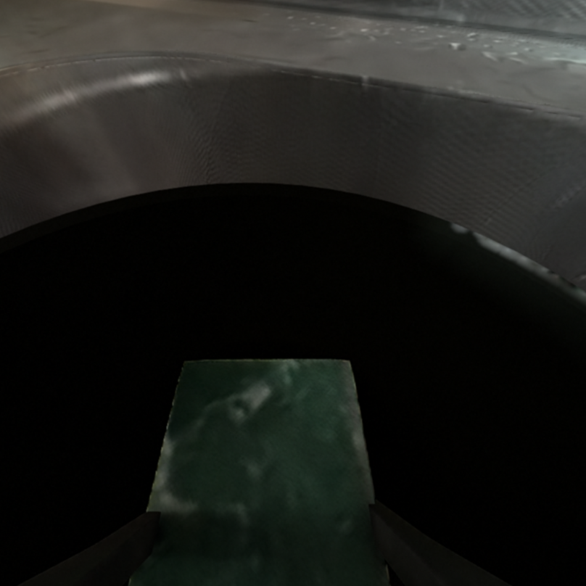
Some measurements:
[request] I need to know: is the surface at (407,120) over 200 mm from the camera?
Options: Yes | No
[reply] No
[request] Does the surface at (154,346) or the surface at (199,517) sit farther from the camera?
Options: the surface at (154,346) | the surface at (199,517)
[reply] the surface at (154,346)
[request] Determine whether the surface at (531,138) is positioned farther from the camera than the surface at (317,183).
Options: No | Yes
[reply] No
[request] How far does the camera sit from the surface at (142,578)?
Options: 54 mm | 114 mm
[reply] 54 mm
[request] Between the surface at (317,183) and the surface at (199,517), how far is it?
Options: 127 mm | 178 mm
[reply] 178 mm
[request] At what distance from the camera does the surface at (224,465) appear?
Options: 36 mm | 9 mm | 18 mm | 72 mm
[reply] 72 mm
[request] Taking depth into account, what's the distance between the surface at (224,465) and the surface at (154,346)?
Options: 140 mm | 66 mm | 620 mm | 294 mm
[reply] 66 mm
